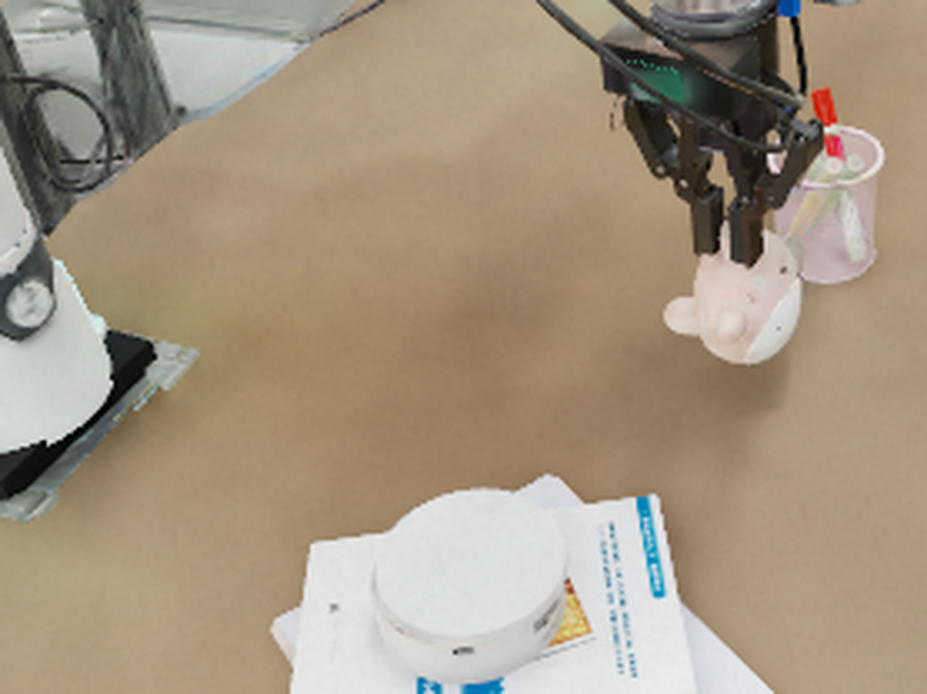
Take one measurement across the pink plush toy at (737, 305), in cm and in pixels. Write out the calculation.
Physical span: about 8.9 cm
Edges: (712, 349), (777, 237)
Span in pixels = sqrt((777 - 712)^2 + (349 - 237)^2) = 129 px
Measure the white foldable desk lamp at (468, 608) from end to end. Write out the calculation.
Physical span: about 12.4 cm
Edges: (468, 491), (468, 683)
Span in pixels = 683 - 491 = 192 px
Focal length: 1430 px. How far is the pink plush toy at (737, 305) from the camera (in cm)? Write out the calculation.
Distance from the camera = focal length * physical span / span in pixels = 1430 * 8.9 / 129 = 98.7 cm
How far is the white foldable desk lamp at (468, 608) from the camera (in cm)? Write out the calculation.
Distance from the camera = focal length * physical span / span in pixels = 1430 * 12.4 / 192 = 92.4 cm
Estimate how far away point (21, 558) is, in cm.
100.4
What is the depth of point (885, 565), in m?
0.912
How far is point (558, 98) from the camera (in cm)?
143.4
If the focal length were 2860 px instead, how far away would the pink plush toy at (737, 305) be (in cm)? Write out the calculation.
Distance from the camera = focal length * physical span / span in pixels = 2860 * 8.9 / 129 = 197.3 cm
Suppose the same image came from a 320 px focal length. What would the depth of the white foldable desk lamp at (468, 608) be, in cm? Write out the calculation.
Distance from the camera = focal length * physical span / span in pixels = 320 * 12.4 / 192 = 20.7 cm
